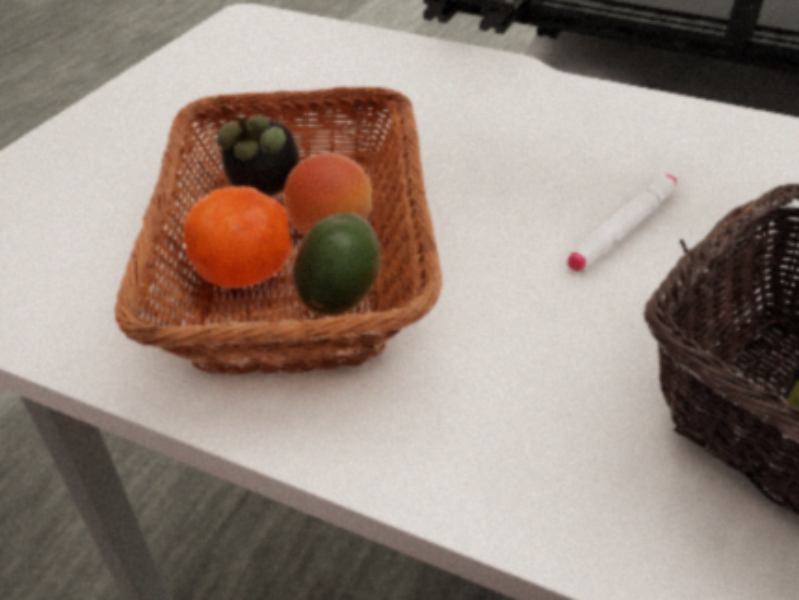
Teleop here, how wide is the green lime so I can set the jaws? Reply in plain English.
2.6 inches, roughly.
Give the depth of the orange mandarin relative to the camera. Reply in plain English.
I'd say 19.7 inches.
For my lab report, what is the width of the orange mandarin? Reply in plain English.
I'd estimate 2.8 inches.
